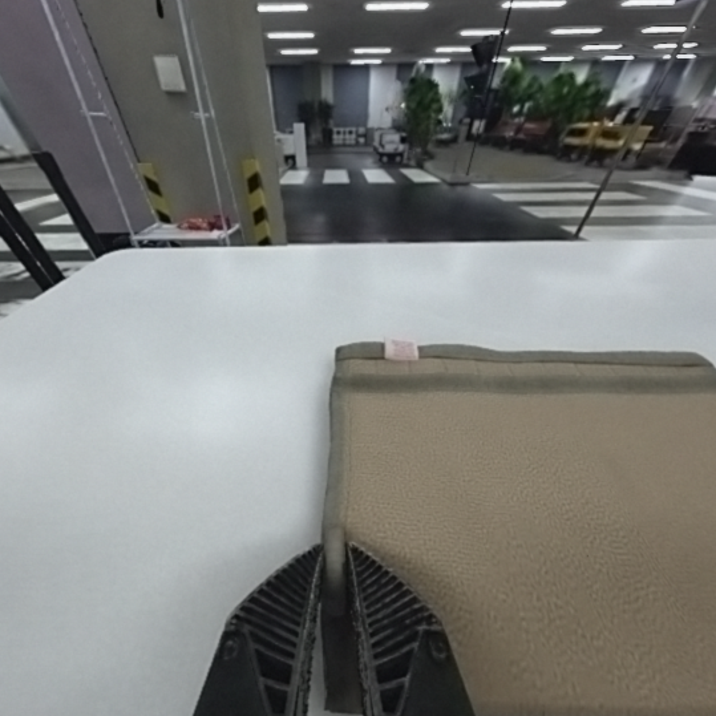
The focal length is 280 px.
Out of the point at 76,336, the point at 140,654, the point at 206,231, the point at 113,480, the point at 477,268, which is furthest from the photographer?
the point at 206,231

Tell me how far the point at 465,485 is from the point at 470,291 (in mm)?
293

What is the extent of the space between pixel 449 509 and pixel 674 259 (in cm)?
62.1

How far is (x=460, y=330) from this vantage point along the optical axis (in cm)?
31.8

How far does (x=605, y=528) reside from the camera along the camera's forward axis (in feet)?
0.515

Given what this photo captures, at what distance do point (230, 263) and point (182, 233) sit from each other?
1.545 m

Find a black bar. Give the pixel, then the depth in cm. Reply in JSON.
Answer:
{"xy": [53, 179], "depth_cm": 116.1}

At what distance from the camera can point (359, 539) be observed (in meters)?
0.137

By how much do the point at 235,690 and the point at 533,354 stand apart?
0.919 ft

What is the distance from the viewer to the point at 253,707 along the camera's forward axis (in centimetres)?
6.7

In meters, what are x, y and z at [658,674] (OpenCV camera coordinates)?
(0.118, 0.126, 0.121)

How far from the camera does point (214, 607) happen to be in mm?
127

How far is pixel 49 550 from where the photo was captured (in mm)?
136

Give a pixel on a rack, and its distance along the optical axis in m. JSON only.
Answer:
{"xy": [174, 234], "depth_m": 1.547}

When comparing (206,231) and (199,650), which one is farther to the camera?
(206,231)

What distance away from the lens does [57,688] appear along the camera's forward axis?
0.103 m

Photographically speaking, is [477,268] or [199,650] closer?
[199,650]

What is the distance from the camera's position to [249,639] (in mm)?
82

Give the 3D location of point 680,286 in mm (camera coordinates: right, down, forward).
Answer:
(435, -98, 424)
